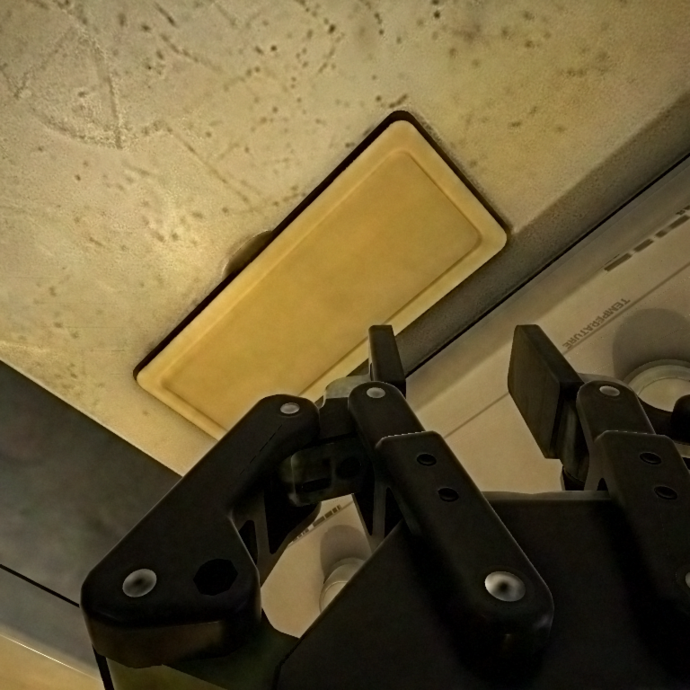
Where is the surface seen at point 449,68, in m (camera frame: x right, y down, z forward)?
(0.049, -0.130, 0.268)

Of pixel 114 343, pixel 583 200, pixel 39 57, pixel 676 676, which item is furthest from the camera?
pixel 114 343

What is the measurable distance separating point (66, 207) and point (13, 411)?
0.225 metres

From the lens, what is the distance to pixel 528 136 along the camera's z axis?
0.284 meters

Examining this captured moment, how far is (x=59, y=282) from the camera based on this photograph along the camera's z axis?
31.9 centimetres

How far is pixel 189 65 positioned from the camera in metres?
0.265

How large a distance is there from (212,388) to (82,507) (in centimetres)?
17.9

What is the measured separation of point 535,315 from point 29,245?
0.267 metres

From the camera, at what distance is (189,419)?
1.185ft

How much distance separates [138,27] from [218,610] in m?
0.266

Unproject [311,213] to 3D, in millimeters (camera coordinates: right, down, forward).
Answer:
(-17, -68, 295)

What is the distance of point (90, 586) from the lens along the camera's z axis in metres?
0.076

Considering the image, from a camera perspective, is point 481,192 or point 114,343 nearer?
point 481,192

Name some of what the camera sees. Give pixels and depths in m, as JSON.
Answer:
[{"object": "beige rectangular slab", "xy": [321, 273], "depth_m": 0.314}]

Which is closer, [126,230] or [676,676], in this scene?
[676,676]

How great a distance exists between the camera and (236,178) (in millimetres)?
292

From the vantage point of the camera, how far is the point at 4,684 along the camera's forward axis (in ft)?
1.239

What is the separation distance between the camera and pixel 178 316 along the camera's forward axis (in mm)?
331
